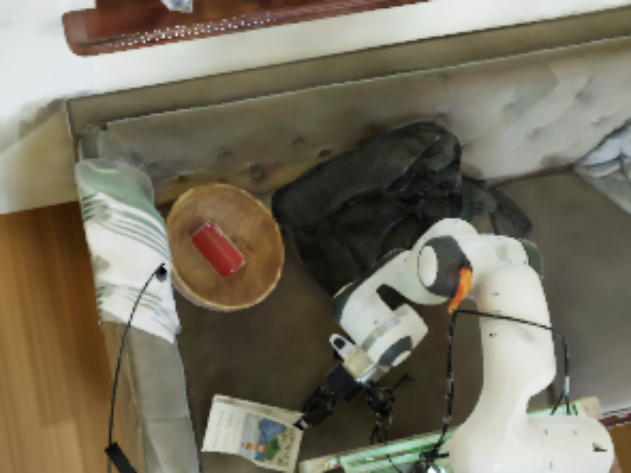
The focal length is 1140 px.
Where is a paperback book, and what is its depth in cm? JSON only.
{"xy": [279, 448], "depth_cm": 238.5}
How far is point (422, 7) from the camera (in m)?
2.334
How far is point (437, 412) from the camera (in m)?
2.477
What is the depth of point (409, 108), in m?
2.418
